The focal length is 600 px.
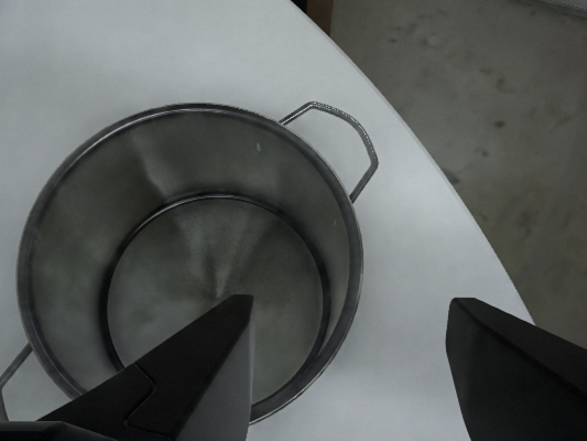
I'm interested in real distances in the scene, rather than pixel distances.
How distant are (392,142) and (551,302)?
0.86m

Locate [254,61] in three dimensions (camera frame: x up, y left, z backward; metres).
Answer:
(0.070, 0.017, -0.265)

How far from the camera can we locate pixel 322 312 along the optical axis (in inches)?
9.10

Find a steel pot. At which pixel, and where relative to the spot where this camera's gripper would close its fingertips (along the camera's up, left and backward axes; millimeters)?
(128, 251), offset (6, 75, -128)

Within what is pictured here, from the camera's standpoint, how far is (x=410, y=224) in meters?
0.24

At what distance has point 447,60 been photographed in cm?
114.5

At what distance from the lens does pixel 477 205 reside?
1.05 meters

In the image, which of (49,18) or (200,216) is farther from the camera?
(49,18)

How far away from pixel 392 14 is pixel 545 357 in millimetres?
1184

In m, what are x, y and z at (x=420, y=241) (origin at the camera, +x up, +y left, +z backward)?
(-0.009, -0.051, -0.241)

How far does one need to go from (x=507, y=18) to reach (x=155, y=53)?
1.08 m

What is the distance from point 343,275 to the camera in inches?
7.39

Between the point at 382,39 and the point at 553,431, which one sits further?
the point at 382,39

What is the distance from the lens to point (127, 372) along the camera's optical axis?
7.0 centimetres

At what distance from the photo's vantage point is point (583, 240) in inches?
40.87

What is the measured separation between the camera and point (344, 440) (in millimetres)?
217

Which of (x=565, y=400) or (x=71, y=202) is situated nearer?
(x=565, y=400)

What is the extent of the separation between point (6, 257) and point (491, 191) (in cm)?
95.0
